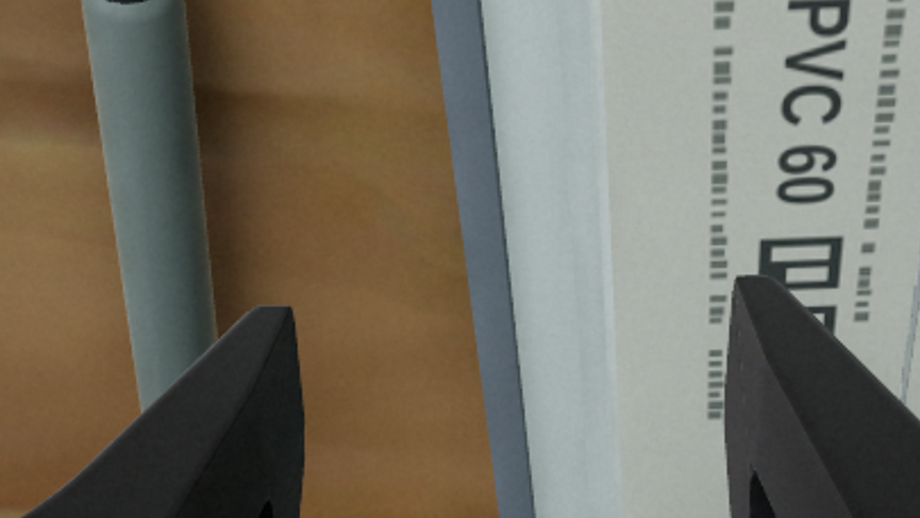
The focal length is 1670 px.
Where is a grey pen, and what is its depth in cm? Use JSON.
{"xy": [144, 135], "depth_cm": 22.5}
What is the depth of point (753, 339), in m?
0.111
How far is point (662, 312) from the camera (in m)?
0.213
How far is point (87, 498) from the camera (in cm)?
9.0
